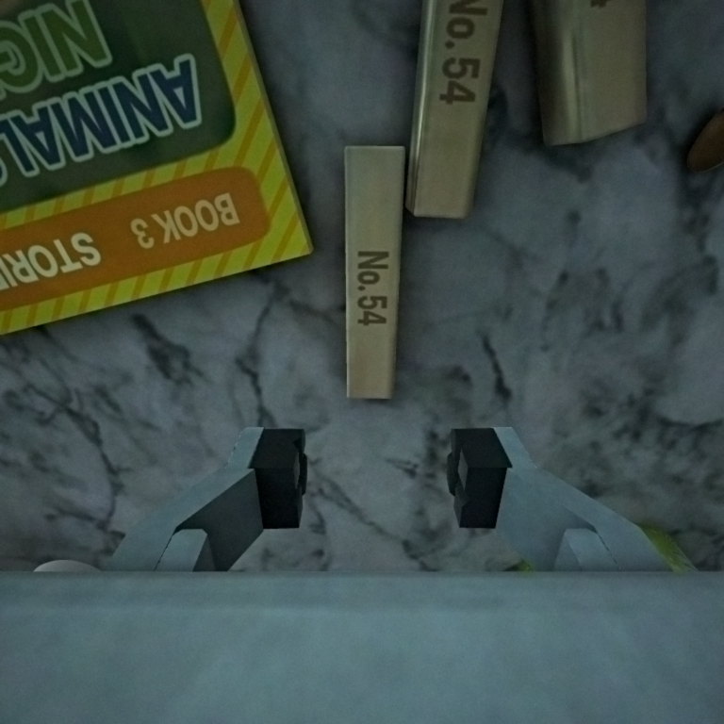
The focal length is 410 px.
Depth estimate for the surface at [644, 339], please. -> 0.153 m.
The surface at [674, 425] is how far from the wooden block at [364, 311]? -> 0.144 m.
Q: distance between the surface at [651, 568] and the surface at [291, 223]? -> 0.118 m.
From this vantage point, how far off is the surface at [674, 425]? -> 0.170 m.
